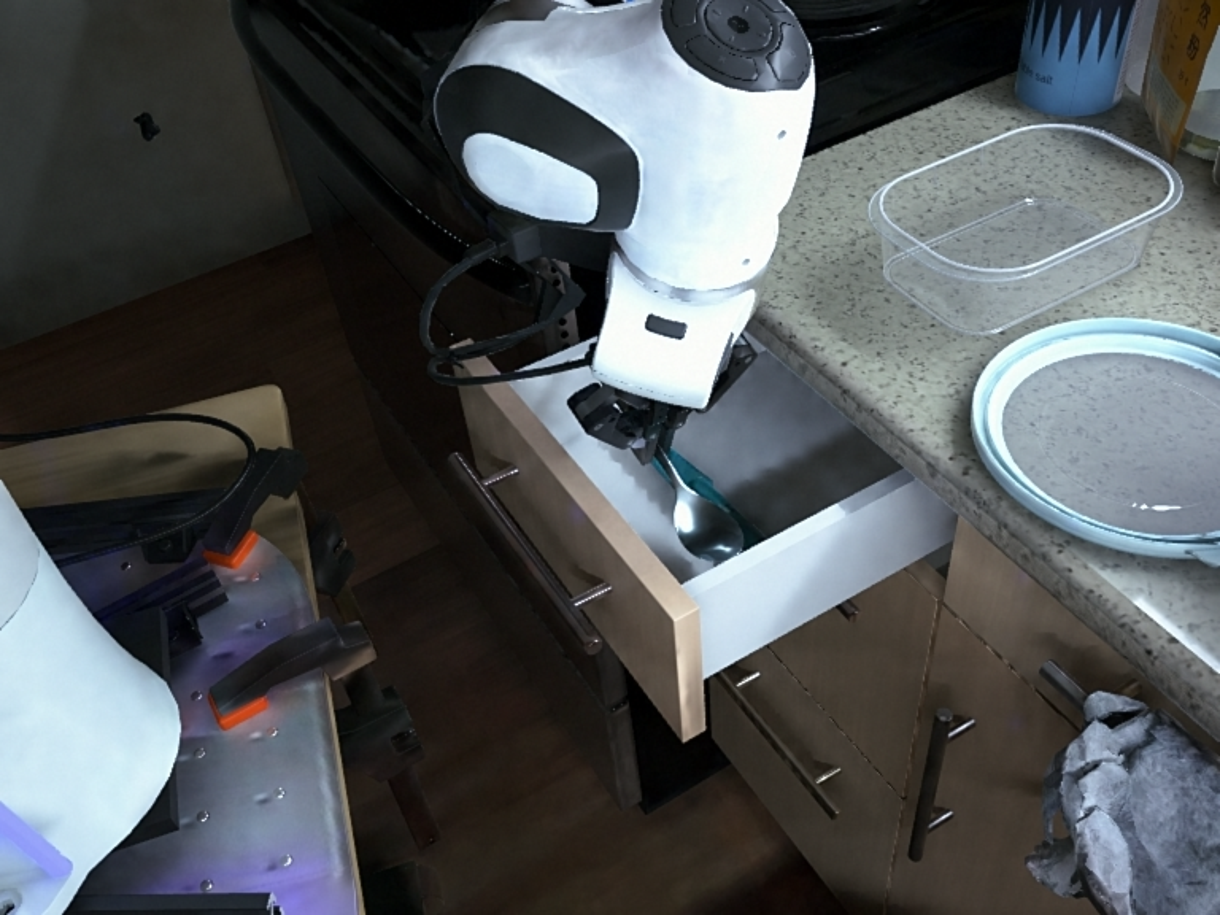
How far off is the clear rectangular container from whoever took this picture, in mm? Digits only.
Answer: 702
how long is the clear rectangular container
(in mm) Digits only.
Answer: 200
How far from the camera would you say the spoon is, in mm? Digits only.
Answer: 770
